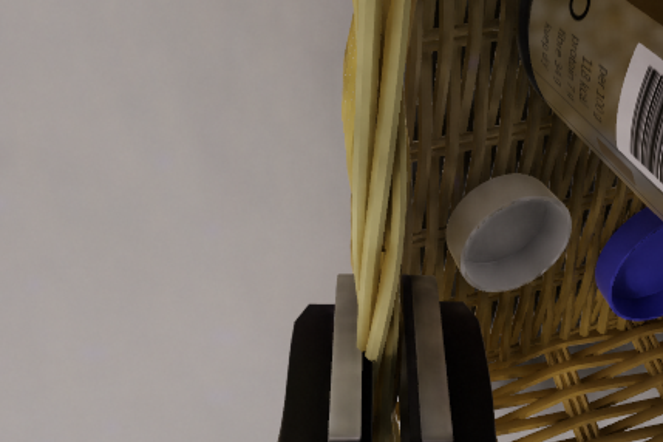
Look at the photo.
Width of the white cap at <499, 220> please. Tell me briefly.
Somewhere near 2.9 cm.
